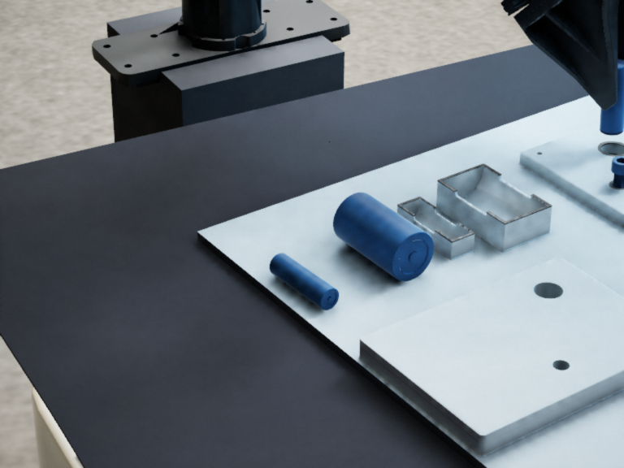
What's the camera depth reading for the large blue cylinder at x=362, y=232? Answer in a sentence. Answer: It's about 97.4 cm away.
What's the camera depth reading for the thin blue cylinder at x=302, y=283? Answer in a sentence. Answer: It's about 94.9 cm away.
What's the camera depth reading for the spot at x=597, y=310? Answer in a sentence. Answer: It's about 92.1 cm away.
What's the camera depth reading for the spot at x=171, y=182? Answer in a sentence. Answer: It's about 108.5 cm away.
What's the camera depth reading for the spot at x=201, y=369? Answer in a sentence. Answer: It's about 90.6 cm away.
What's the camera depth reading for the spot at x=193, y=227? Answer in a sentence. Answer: It's about 103.5 cm away.
